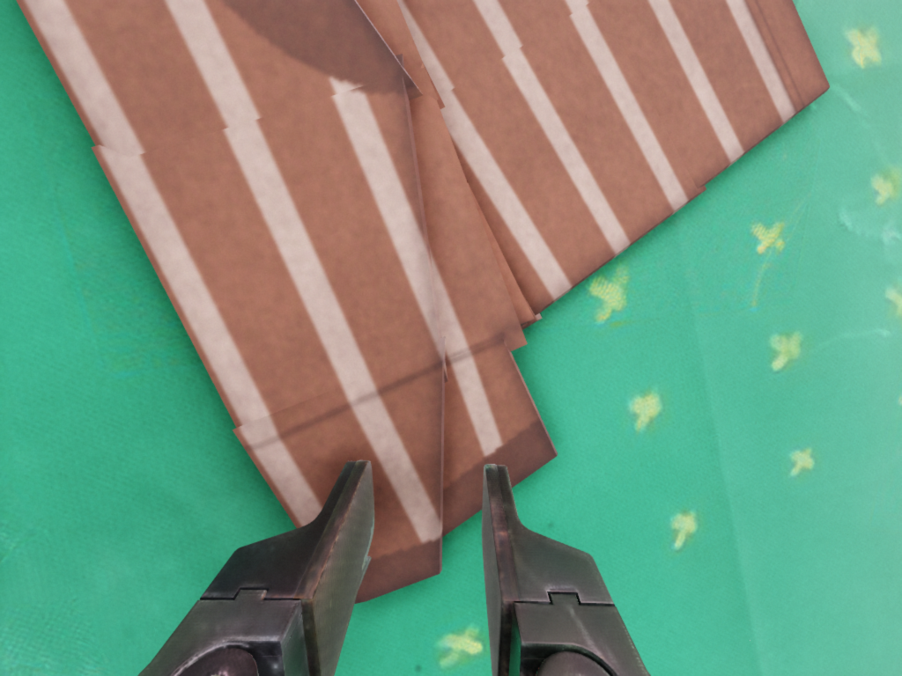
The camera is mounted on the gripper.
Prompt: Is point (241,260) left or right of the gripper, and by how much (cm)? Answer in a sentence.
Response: I need to move sideways to line up with point (241,260), and the move is 4.3 centimetres to the left.

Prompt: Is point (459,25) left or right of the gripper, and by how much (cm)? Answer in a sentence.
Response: I need to move sideways to line up with point (459,25), and the move is 0.9 centimetres to the right.

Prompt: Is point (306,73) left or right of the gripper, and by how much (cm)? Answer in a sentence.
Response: I need to move sideways to line up with point (306,73), and the move is 2.8 centimetres to the left.

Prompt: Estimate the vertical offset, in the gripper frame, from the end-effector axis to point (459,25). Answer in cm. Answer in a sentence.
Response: For the arm to point straight at point (459,25), its up/down shift in the gripper's own frame is 12.5 centimetres up.

